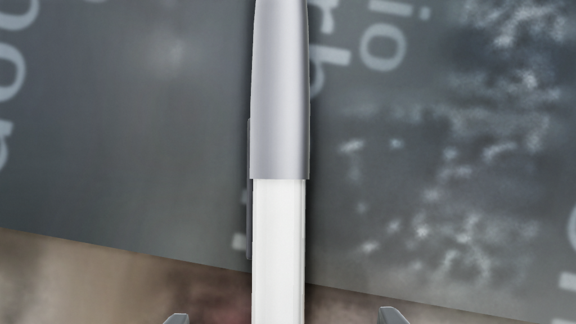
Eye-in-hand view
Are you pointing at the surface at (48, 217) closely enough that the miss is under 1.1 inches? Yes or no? No.
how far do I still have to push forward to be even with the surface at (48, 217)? Roughly 0.7 inches ahead of the tips.
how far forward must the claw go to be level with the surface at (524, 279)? About 0.4 inches, forward only.
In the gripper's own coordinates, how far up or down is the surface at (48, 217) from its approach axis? The up/down offset of the surface at (48, 217) from the tool axis, in the tool frame, is 0.6 inches up.
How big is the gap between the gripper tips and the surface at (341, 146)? The gap is 1.5 inches.
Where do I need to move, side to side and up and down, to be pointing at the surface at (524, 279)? Move 1.9 inches to the right and 0.2 inches up.
